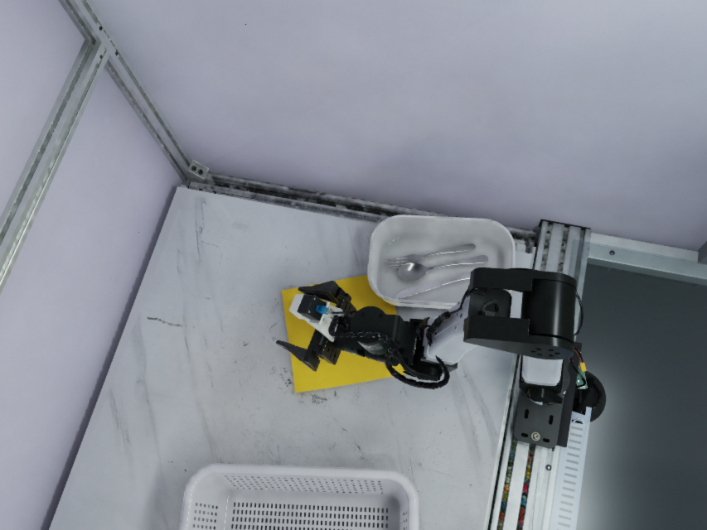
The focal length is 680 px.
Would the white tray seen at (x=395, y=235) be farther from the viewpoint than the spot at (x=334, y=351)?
Yes
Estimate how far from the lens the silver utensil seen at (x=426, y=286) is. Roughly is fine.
1.2 m
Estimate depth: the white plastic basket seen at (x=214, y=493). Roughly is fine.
1.1 m
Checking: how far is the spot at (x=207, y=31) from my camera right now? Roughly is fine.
1.0 m
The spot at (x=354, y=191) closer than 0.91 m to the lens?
No
